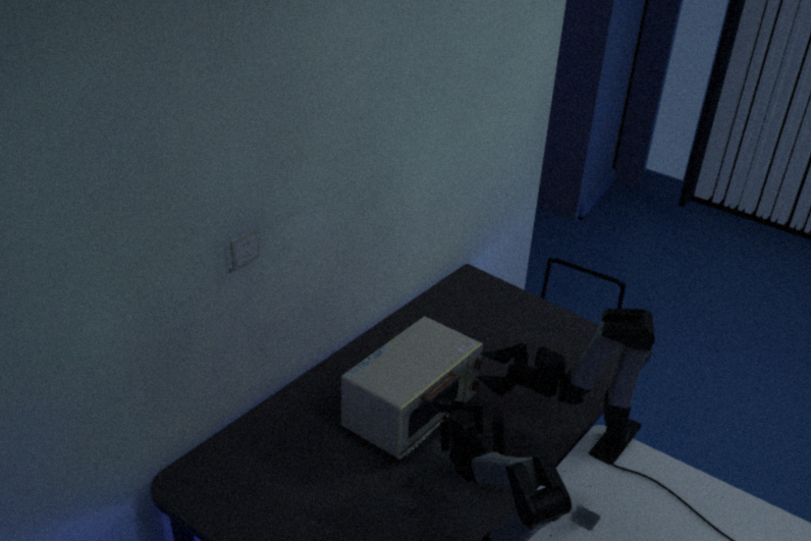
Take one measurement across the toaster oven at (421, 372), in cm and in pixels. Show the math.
Physical span ~ 40.0 cm
Edge pixels: (355, 433), (463, 335)
Span in pixels = sqrt((463 - 355)**2 + (433 - 335)**2) = 146 px
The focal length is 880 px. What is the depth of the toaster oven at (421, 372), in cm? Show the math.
Distance = focal length * physical span / span in pixels = 880 * 40.0 / 146 = 241.1 cm
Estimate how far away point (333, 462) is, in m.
2.304
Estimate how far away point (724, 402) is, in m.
3.730
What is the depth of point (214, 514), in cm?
214.9
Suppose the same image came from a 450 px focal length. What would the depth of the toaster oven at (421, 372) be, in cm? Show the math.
Distance = focal length * physical span / span in pixels = 450 * 40.0 / 146 = 123.3 cm
